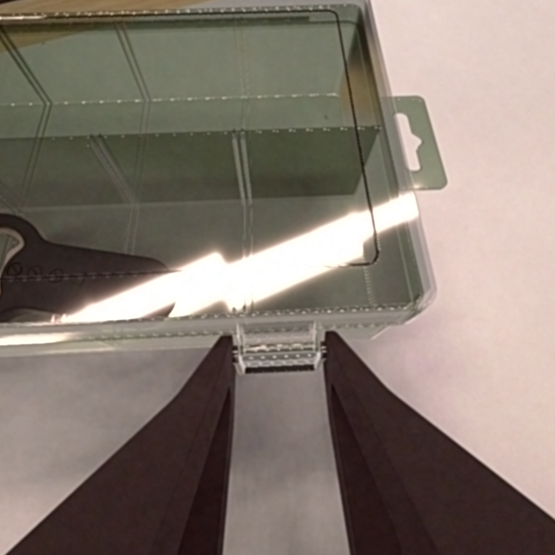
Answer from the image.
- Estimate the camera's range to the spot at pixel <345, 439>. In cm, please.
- 9.3 centimeters or so.
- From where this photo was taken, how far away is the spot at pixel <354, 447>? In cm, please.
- Its depth is about 9.2 centimeters.
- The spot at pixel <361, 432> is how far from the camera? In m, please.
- Roughly 0.070 meters from the viewpoint.
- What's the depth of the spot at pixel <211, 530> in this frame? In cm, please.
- Roughly 8.2 centimeters from the viewpoint.
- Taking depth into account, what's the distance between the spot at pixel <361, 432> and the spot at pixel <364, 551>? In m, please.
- Best guess: 0.032 meters.
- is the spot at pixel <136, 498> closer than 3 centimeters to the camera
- no
